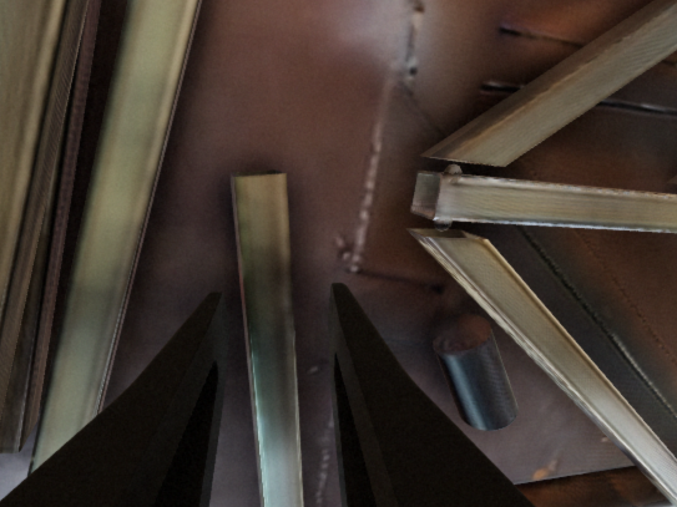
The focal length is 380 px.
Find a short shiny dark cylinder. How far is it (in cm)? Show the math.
Position in the image: (489, 390)
Edges: (453, 315), (496, 429)
Apparent size = √((496 - 453)² + (429 - 315)²) = 122 px
Actual size ≈ 3.8 cm
Depth = focal length × actual size / apparent size = 380 × 3.8 / 122 = 11.8 cm
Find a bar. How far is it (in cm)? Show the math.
Position in the image: (264, 297)
Edges: (245, 343), (295, 339)
Apparent size = √((295 - 245)² + (343 - 339)²) = 50 px
Actual size ≈ 1.2 cm
Depth = focal length × actual size / apparent size = 380 × 1.2 / 50 = 9.1 cm
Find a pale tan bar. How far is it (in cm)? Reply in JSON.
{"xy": [11, 11], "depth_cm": 5.6}
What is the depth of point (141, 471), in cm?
4.5
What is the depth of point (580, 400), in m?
0.133
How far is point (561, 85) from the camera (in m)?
0.097
